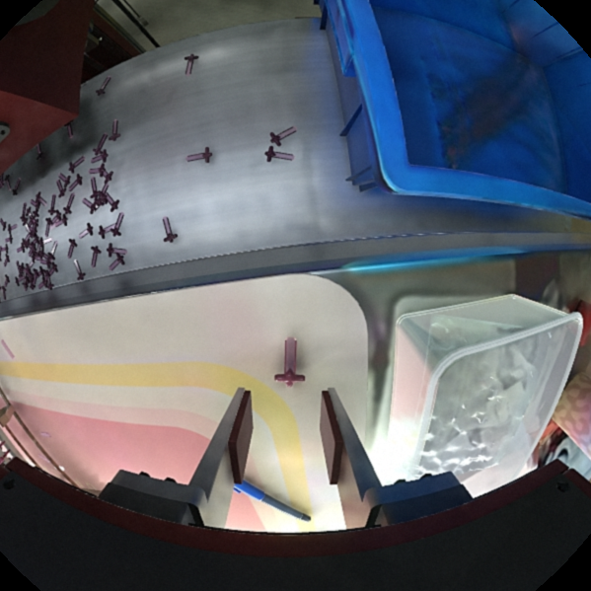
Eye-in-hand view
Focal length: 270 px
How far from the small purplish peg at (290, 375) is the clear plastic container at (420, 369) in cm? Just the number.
7.2
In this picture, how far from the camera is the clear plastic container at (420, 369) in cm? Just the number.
10.8
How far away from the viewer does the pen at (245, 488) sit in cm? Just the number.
17.6
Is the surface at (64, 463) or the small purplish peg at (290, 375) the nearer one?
small purplish peg at (290, 375)
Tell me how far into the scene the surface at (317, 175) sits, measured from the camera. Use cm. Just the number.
25.7
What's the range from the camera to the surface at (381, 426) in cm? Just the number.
17.4
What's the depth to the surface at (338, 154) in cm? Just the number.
25.1
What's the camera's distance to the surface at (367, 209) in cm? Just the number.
26.9
